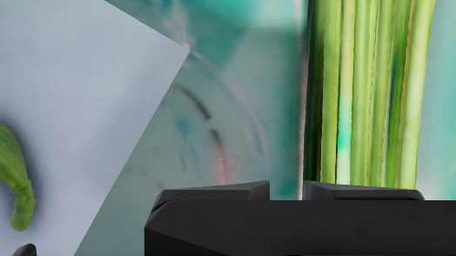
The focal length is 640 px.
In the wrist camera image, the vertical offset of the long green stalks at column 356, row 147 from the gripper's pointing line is 0.5 centimetres up.
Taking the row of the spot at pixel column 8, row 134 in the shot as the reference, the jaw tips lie below it.
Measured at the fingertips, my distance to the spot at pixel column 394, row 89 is 6.4 centimetres.
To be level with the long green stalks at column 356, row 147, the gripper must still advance 3.7 centimetres.
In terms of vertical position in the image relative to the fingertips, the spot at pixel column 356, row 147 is further up.
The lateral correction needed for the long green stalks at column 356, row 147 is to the right.
